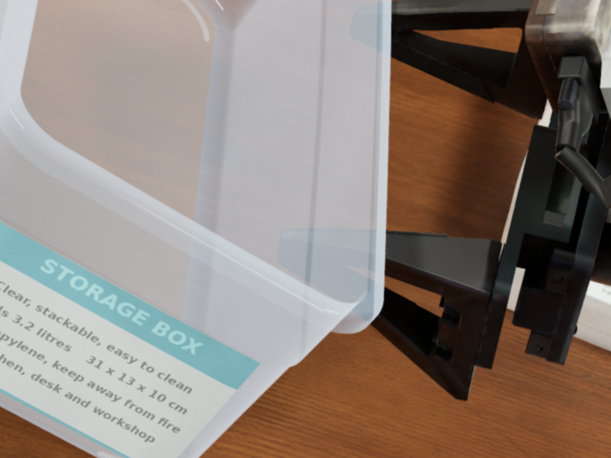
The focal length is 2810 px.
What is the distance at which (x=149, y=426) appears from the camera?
0.845 m

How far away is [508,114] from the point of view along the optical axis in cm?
118.0

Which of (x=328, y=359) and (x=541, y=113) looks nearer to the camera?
(x=541, y=113)

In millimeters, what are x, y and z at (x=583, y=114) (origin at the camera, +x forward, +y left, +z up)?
(868, -86, 35)

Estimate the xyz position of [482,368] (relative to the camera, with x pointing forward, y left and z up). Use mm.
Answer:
(1125, -71, -56)

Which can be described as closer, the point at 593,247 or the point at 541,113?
the point at 593,247

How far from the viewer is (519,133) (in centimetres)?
117.7

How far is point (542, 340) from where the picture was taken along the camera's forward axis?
93.7cm

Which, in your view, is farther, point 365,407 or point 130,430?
point 365,407

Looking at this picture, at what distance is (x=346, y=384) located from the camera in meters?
1.106

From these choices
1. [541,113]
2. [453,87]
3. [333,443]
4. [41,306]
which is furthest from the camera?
[453,87]

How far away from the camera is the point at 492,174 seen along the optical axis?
1165 mm

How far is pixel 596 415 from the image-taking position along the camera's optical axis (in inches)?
44.47

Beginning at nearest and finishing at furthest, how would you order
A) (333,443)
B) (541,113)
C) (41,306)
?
(41,306), (541,113), (333,443)

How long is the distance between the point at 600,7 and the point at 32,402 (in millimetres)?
212

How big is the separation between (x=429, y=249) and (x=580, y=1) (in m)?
0.094

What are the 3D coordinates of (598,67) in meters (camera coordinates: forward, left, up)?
(0.875, -0.091, 0.050)

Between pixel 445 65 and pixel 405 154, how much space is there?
16.9 centimetres

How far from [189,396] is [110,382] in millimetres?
24

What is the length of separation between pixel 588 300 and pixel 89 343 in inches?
13.26

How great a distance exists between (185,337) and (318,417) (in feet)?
0.918

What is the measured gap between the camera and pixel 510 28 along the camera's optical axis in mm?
1199

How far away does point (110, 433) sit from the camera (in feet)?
2.781
